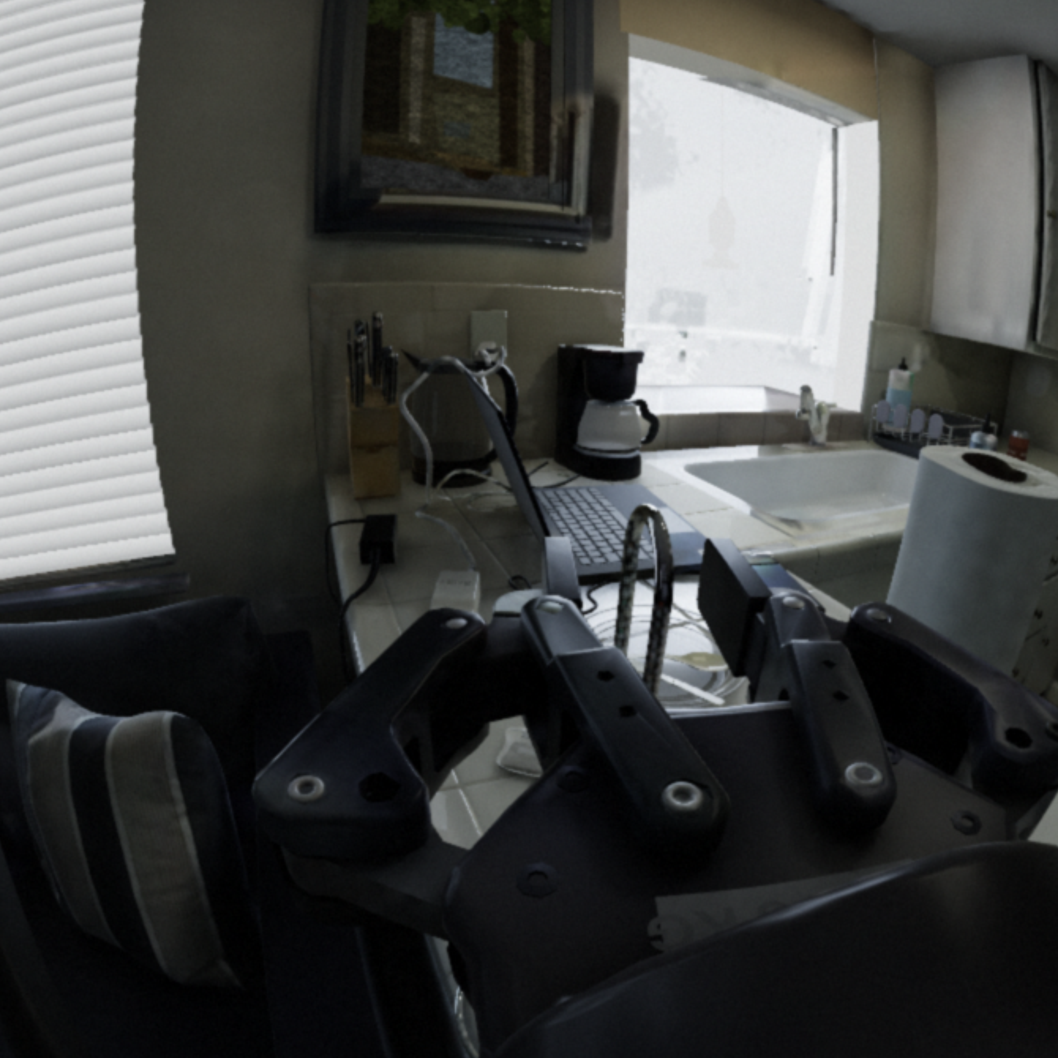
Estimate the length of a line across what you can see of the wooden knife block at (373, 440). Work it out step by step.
Physical size ≈ 19.6 cm
Edge pixels: (372, 385), (376, 498)
Size in the image = √((376 − 372)² + (498 − 385)²) = 113 px
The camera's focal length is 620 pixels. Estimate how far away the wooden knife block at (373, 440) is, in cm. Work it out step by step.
Depth = focal length × physical size / size in the image = 620 × 19.6 / 113 = 107.5 cm
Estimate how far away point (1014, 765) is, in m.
0.071
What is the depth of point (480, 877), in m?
0.064
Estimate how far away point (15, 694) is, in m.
0.656
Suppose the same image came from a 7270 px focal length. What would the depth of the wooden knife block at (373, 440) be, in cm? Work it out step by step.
Depth = focal length × physical size / size in the image = 7270 × 19.6 / 113 = 1261.0 cm
